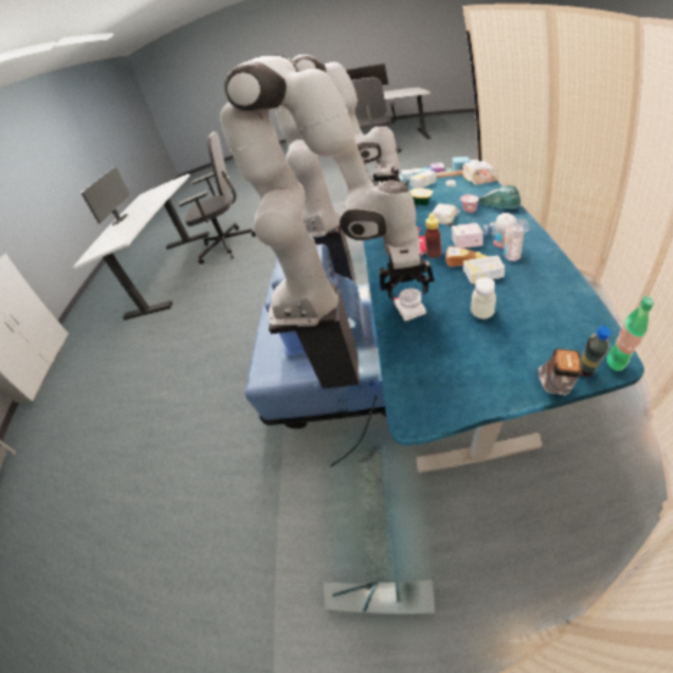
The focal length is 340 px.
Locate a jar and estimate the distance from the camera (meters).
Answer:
(551,381), 0.642 meters

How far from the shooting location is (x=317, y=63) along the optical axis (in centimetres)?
82.5

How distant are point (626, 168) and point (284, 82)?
1841 mm

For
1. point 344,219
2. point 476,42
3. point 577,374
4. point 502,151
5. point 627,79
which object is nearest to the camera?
point 577,374

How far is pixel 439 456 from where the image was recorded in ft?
4.44

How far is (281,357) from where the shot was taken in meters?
1.43

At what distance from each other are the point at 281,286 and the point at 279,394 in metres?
0.52

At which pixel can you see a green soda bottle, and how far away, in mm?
(633,332), 540 mm

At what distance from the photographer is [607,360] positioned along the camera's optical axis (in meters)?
0.65

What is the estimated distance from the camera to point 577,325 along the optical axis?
76.1cm

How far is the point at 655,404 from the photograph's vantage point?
1.09m

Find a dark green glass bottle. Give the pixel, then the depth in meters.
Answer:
[495, 197], 1.181 meters

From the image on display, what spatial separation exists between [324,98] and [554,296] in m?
0.81

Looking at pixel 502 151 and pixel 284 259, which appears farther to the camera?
pixel 502 151

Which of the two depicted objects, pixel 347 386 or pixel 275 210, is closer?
pixel 275 210

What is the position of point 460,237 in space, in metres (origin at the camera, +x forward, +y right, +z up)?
(1.058, 0.423, 0.334)

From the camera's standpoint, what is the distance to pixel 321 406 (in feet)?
4.50

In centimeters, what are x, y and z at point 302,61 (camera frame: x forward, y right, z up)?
(80.7, -11.1, 86.5)

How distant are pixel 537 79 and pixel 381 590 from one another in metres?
2.55

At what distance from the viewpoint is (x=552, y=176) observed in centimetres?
158.7
